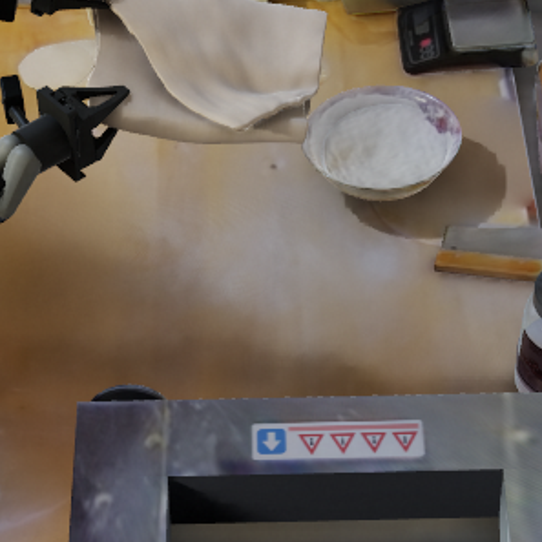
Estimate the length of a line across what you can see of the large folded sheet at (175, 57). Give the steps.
True span ~ 26.5 cm
Endpoints: (95, 47), (318, 75)
Apparent span = sqrt((318 - 95)**2 + (75 - 47)**2) = 225 px
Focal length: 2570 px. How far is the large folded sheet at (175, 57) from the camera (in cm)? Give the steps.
Distance = focal length * true span / apparent span = 2570 * 26.5 / 225 = 302.7 cm
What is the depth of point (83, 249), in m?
3.531
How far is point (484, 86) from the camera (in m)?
3.768
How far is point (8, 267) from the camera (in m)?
3.507
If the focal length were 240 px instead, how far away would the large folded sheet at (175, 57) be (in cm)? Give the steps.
Distance = focal length * true span / apparent span = 240 * 26.5 / 225 = 28.3 cm
